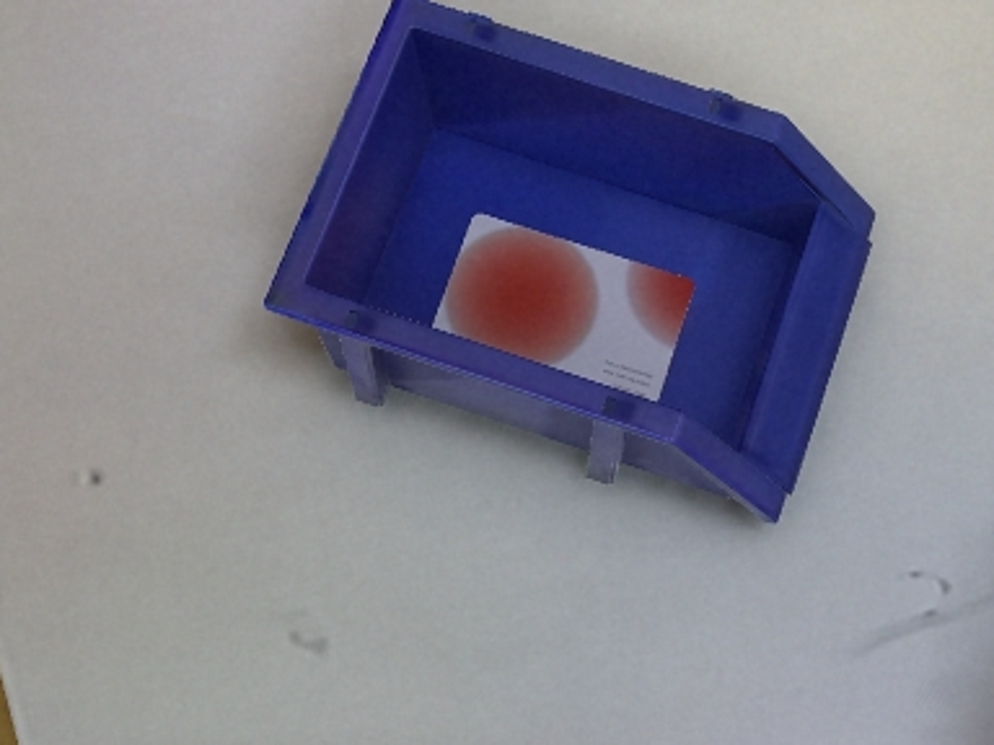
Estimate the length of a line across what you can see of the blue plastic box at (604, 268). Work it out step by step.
Real size ≈ 18.8 cm
Endpoints: (318, 173), (839, 346)
Size in pixels = √((839 - 318)² + (346 - 173)²) = 549 px
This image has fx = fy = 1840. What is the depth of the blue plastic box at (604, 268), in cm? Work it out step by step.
Depth = focal length · real size / size in pixels = 1840 · 18.8 / 549 = 63.0 cm
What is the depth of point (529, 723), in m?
0.62
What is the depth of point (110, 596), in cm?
63.2
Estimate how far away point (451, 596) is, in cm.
63.7
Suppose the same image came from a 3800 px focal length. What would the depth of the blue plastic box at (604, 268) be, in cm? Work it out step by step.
Depth = focal length · real size / size in pixels = 3800 · 18.8 / 549 = 130.1 cm
